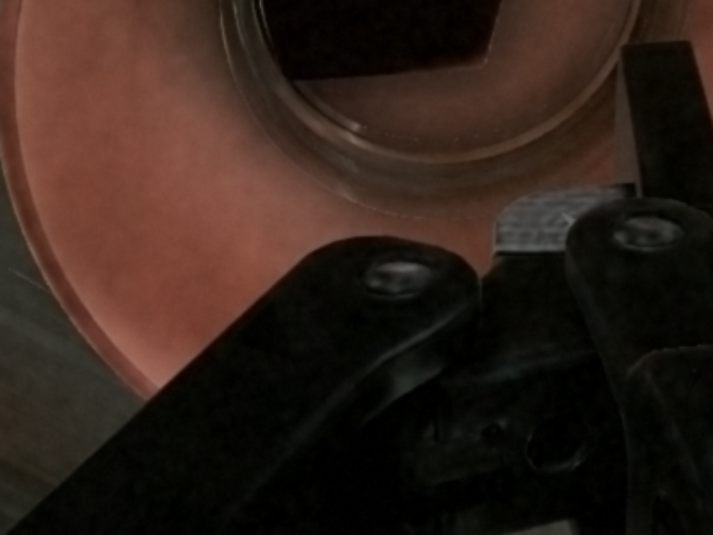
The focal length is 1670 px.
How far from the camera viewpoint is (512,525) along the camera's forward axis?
0.126 m

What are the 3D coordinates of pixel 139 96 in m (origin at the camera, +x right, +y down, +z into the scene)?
(-0.038, -0.030, 0.301)

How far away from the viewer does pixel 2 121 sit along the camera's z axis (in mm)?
250

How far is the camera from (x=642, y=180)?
0.443 feet

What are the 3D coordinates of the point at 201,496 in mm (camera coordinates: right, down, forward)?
(-9, 13, 98)

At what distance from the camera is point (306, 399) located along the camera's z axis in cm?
10.7

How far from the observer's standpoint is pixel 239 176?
0.319 meters

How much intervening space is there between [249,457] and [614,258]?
0.032m

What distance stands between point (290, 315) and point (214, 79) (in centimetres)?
20.5

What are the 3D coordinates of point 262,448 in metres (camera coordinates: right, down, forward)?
(-0.006, 0.011, 0.102)

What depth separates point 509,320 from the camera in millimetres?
123

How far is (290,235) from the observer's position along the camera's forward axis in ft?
1.056

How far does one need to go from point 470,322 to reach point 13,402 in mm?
248

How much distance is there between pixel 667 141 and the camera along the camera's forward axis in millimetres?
140

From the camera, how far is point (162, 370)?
280 millimetres
